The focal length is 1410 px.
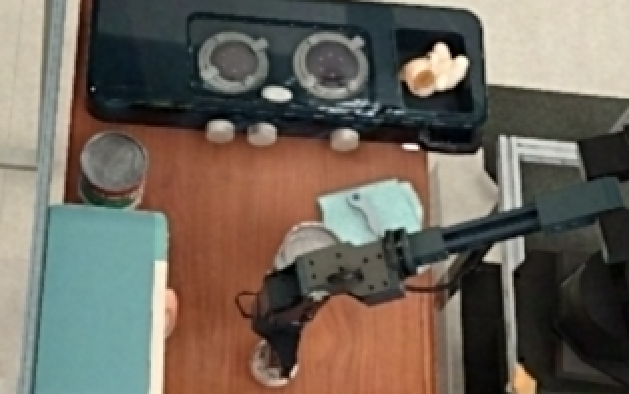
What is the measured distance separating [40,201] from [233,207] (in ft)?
1.265

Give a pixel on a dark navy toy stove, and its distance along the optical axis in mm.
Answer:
(293, 78), 1490 mm

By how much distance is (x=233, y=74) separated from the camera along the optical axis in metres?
1.472

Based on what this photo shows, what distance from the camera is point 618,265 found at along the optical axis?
139.2 cm

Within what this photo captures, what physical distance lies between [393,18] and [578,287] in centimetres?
36.2

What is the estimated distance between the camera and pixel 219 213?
1.453 metres

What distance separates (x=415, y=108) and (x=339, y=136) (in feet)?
0.351

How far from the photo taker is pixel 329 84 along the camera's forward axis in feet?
4.890

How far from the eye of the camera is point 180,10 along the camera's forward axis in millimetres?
1493

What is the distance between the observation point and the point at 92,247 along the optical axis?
124.6cm

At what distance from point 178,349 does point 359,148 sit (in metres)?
0.303

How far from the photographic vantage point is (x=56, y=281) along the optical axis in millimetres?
1227

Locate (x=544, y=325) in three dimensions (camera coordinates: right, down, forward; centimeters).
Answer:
(24.4, 13.6, 149.3)

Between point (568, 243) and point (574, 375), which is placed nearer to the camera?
point (574, 375)

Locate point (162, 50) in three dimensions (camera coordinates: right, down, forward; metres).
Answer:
(-0.158, -0.151, 1.469)

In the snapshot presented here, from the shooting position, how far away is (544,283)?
1514 millimetres
